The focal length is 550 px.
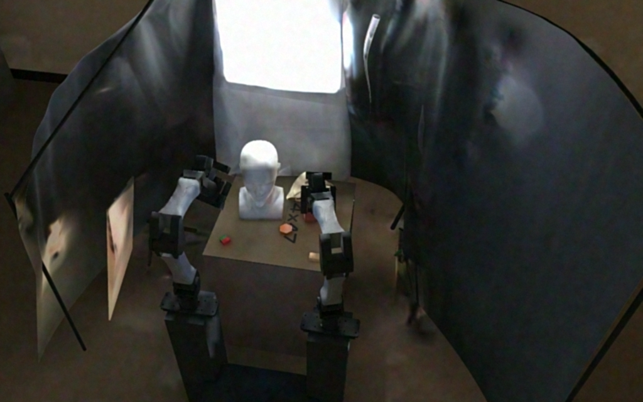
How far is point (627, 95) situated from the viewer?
1.30 m

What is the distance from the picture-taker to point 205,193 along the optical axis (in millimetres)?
1897

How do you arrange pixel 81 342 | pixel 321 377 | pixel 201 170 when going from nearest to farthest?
pixel 201 170
pixel 321 377
pixel 81 342

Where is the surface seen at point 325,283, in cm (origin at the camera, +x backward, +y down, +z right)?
(-171.1, 25.7, 1.3)

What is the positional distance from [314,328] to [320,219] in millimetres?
425

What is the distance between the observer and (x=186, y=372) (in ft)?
6.99

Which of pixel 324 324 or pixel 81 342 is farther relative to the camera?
pixel 81 342

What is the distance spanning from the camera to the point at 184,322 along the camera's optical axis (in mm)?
1887

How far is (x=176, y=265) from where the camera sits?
1.71m

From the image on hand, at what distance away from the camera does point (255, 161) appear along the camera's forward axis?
2044mm

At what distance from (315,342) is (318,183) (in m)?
0.53

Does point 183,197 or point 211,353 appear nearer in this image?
point 183,197

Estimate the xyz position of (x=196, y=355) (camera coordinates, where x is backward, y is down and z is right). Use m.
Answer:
(-2.029, 0.570, -0.463)

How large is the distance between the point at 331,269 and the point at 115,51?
907 mm

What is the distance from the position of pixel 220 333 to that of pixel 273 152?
73.0 centimetres

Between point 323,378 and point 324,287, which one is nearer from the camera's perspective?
point 324,287

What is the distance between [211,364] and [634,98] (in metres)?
1.62

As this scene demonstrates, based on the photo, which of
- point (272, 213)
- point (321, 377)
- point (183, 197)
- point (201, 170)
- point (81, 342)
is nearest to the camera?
point (183, 197)

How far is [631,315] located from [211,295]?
1315 mm

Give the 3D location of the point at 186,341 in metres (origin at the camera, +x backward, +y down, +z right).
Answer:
(-1.971, 0.504, -0.484)

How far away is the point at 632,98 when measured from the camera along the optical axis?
4.224 ft

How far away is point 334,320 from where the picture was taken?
1.82 meters

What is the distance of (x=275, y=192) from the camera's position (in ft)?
7.35
